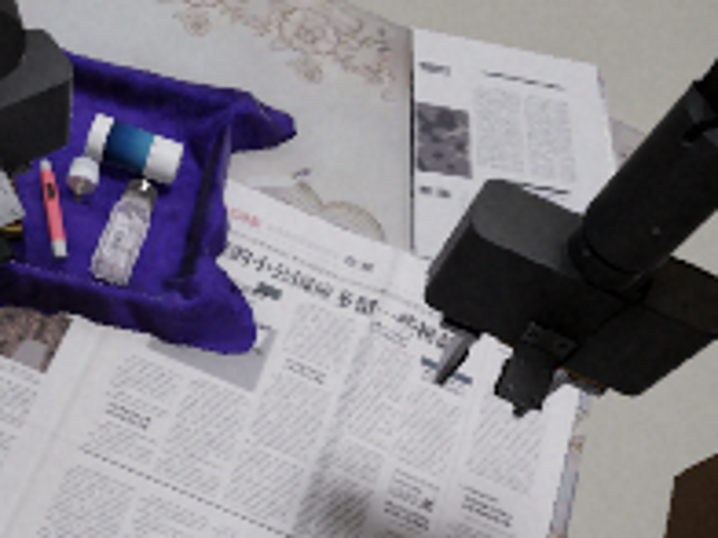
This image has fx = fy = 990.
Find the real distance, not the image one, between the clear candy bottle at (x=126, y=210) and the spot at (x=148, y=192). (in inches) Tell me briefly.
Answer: About 1.1 inches, straight-line.
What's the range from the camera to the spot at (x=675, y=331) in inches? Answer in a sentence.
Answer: It's about 21.5 inches away.
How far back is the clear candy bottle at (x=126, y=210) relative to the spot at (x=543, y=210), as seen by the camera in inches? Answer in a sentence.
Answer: My estimate is 9.2 inches.
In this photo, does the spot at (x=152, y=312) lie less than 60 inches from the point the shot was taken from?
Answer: yes
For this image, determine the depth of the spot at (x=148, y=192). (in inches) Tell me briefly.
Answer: 31.9 inches or so.
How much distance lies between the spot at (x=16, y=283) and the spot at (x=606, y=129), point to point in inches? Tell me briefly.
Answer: About 24.0 inches, straight-line.
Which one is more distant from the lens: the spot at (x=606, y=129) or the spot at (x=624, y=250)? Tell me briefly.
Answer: The spot at (x=606, y=129).
